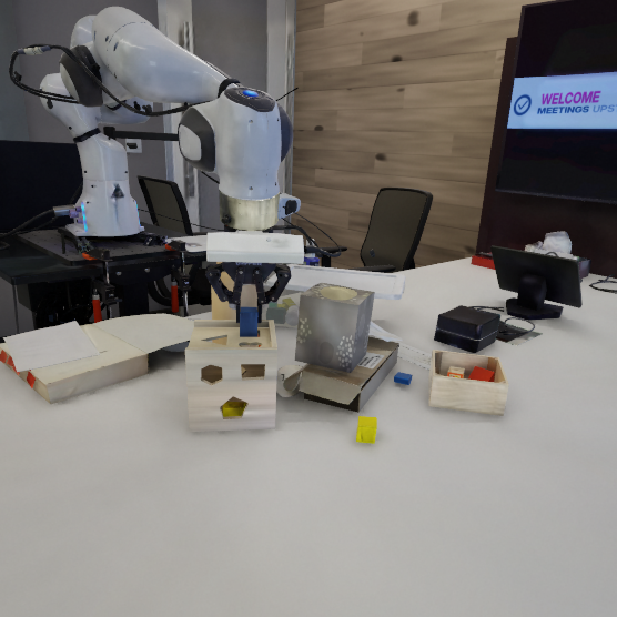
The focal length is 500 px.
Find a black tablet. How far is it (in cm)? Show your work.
Location: (533, 289)
Edges: (534, 253), (540, 319)
Size in the image = √((540 − 534)² + (319 − 253)²) = 66 px
Real size ≈ 19.3 cm
Distance = focal length × real size ÷ size in the image = 500 × 19.3 ÷ 66 = 146.2 cm
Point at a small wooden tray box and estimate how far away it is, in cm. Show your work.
Location: (487, 400)
Edges: (428, 377), (509, 387)
Size in the image = √((509 − 428)² + (387 − 377)²) = 82 px
Real size ≈ 14.5 cm
Distance = focal length × real size ÷ size in the image = 500 × 14.5 ÷ 82 = 88.4 cm
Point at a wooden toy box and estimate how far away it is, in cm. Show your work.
Location: (214, 371)
Edges: (231, 319), (231, 430)
Size in the image = 430 − 319 = 111 px
Real size ≈ 19.4 cm
Distance = focal length × real size ÷ size in the image = 500 × 19.4 ÷ 111 = 87.4 cm
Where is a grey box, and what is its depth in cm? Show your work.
Location: (330, 325)
Edges: (327, 367), (338, 285)
Size in the image = √((338 − 327)² + (367 − 285)²) = 83 px
Real size ≈ 16.2 cm
Distance = focal length × real size ÷ size in the image = 500 × 16.2 ÷ 83 = 97.6 cm
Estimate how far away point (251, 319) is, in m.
0.836
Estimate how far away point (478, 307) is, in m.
1.528
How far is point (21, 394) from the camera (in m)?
0.882
